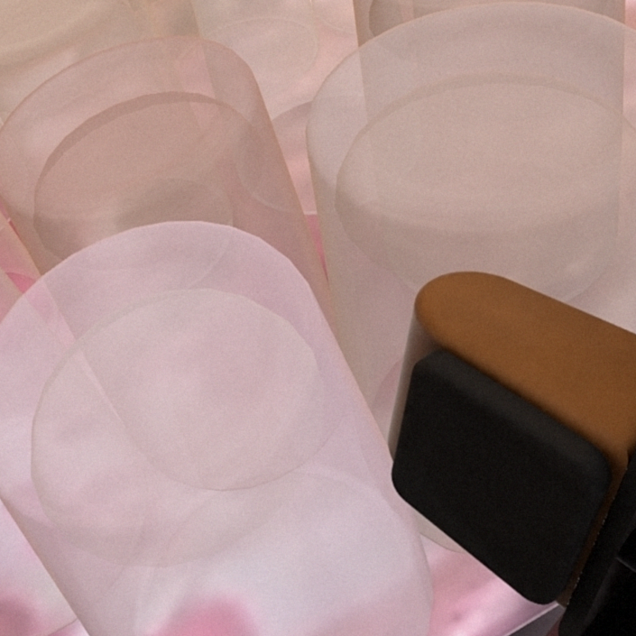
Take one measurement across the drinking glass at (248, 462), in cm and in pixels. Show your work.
Real span ~ 4.8 cm
Edge pixels: (42, 563), (367, 405)
Span in the image = sqrt((367 - 42)**2 + (563 - 405)**2) = 361 px
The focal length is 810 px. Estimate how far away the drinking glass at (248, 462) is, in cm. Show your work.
Distance = focal length * real span / span in the image = 810 * 4.8 / 361 = 10.8 cm
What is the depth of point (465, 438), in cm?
8.5
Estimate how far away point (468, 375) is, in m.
0.08
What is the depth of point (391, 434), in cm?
10.2
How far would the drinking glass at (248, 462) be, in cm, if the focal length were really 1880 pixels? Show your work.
Distance = focal length * real span / span in the image = 1880 * 4.8 / 361 = 25.0 cm
